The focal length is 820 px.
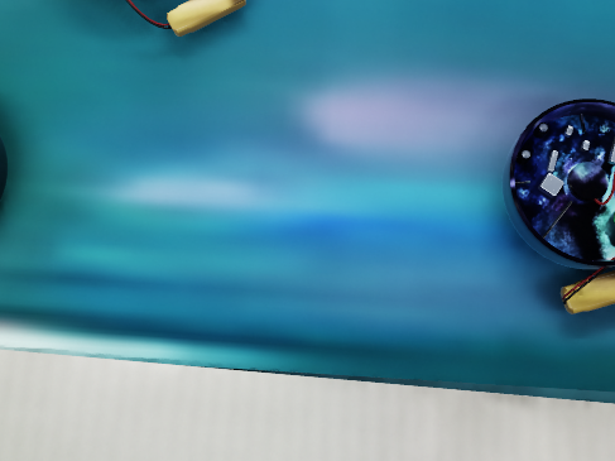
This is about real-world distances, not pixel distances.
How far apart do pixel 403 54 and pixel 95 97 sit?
0.372 ft

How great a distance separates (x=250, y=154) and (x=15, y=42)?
0.098 meters

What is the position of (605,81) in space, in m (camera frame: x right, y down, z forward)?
(0.109, -0.054, 0.290)

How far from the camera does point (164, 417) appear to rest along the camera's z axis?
27.4 cm

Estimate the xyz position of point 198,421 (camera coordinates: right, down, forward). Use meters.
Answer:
(-0.035, 0.060, 0.274)

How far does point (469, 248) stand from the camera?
0.930 ft

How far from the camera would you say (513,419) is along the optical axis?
0.270m

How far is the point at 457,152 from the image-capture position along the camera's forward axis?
0.946ft

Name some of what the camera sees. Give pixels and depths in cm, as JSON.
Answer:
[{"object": "yellow battery", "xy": [182, 24], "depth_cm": 28.9}]

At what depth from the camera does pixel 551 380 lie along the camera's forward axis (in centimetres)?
27.7

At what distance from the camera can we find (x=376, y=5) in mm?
297

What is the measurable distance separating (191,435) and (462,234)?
112 millimetres

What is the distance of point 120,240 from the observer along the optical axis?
0.945 ft

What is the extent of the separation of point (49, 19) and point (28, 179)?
0.061 metres

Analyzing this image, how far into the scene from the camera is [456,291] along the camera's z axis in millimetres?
282
